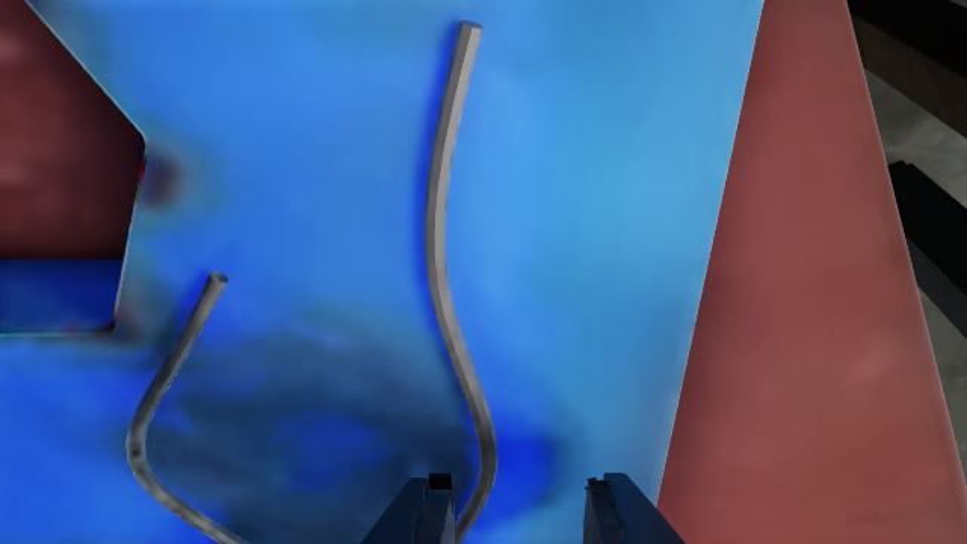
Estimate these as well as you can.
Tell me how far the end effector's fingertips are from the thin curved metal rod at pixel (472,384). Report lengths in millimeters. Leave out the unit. 17
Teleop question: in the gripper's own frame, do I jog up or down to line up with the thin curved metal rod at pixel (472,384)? up
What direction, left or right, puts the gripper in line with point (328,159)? left
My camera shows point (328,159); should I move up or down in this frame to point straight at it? up
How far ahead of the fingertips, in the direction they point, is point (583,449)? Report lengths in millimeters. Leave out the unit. 9
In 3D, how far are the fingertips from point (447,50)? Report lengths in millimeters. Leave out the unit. 55
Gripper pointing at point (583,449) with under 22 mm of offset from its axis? Yep.
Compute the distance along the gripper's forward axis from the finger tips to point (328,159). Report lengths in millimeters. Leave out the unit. 7
